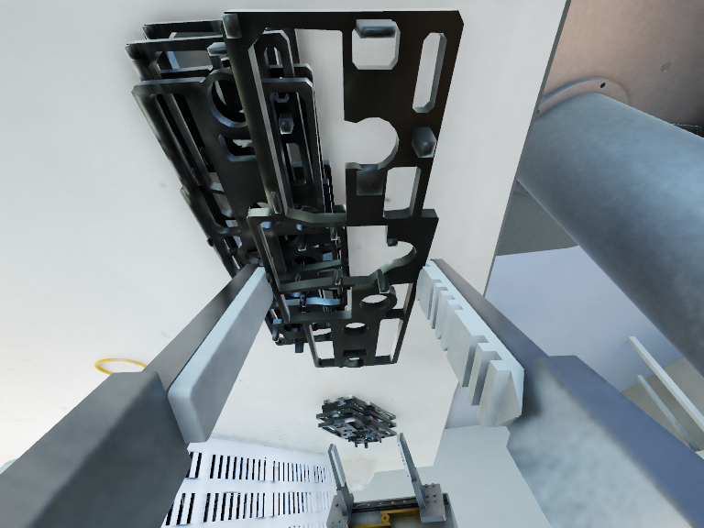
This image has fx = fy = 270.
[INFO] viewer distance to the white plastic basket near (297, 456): 463 mm
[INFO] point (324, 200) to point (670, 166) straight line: 397 mm
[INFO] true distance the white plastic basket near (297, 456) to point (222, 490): 163 mm
